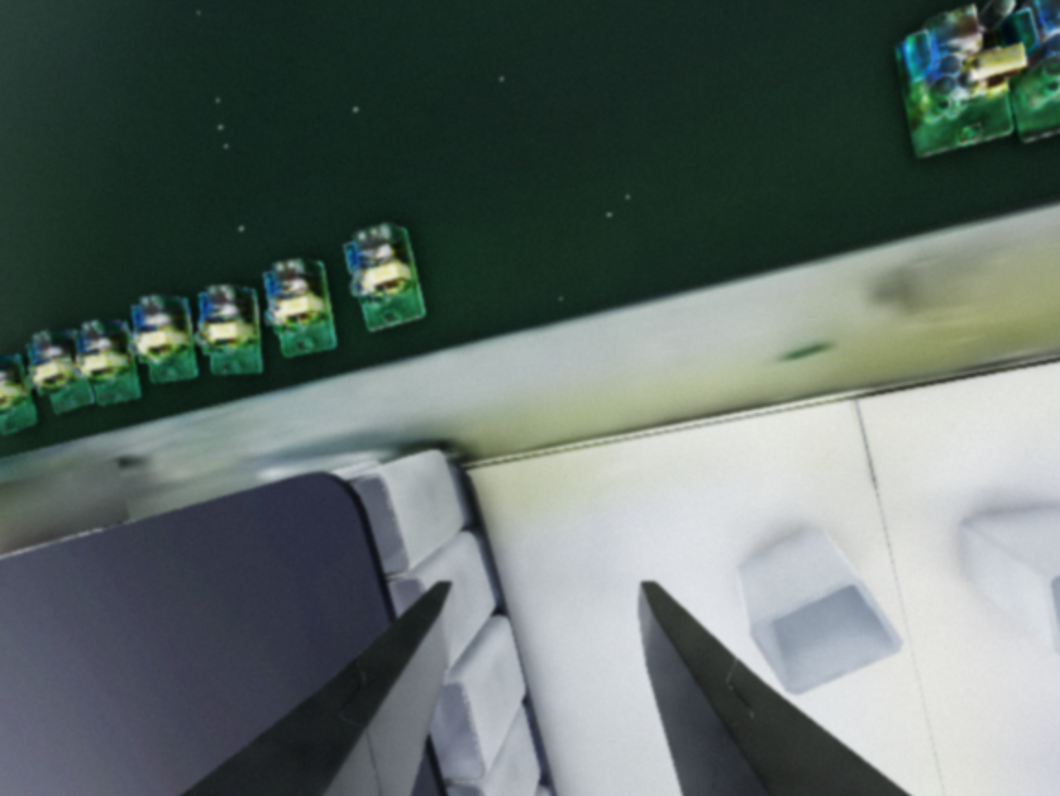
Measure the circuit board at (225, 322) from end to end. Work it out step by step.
Actual span ≈ 4.4 cm
Opposite edges: (223, 285), (230, 373)
Span in the image = √((230 - 223)² + (373 - 285)²) = 88 px
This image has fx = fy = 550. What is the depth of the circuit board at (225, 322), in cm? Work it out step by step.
Distance from the camera = focal length × actual span / span in the image = 550 × 4.4 / 88 = 27.5 cm
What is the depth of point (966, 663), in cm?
19.4
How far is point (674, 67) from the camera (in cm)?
22.0
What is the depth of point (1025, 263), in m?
0.181
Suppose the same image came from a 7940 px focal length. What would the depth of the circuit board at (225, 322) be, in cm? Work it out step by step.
Distance from the camera = focal length × actual span / span in the image = 7940 × 4.4 / 88 = 397.0 cm
